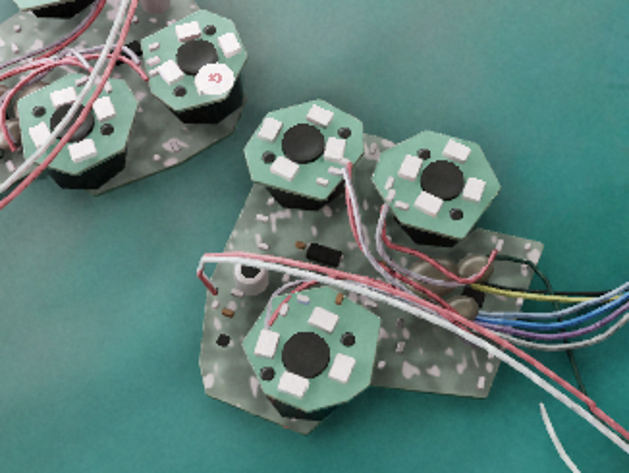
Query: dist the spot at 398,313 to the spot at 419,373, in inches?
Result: 0.4in.
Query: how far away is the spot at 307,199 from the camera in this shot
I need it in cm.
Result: 18.2cm.
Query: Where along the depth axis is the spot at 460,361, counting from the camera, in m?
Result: 0.173m.
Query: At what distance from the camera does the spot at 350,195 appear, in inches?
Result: 6.9in.
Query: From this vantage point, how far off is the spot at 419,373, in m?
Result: 0.172m.
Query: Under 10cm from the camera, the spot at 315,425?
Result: No.
